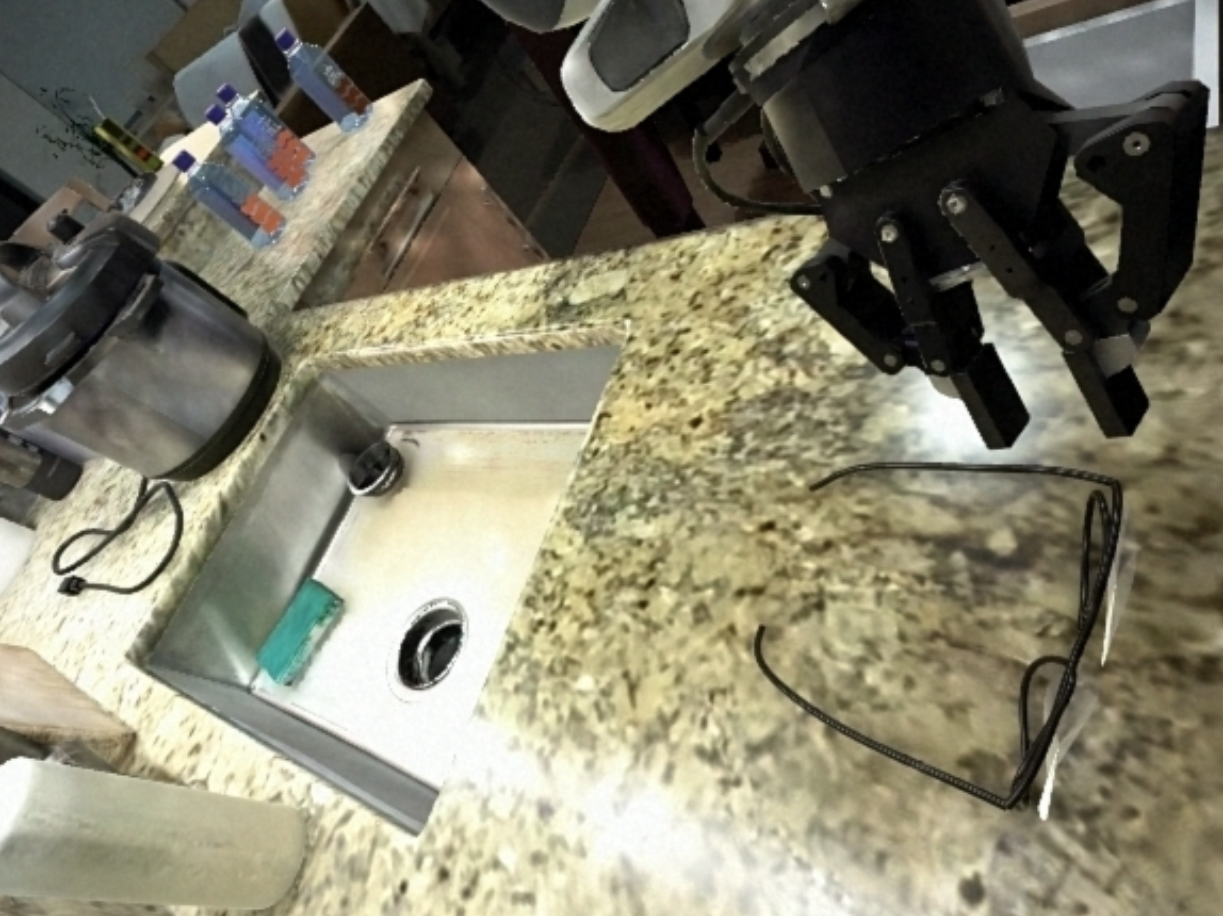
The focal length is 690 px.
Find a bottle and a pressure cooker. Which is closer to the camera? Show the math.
Bottle: pixel (218, 177), depth ≈ 115.3 cm
Pressure cooker: pixel (165, 382), depth ≈ 77.8 cm
Comparison: 77.8 < 115.3
Answer: pressure cooker
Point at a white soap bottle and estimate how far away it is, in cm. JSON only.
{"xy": [84, 851], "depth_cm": 36.1}
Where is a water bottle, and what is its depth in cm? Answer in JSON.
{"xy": [341, 111], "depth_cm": 129.8}
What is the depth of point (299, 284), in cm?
109.7
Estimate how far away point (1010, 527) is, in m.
0.329
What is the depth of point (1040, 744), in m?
0.248
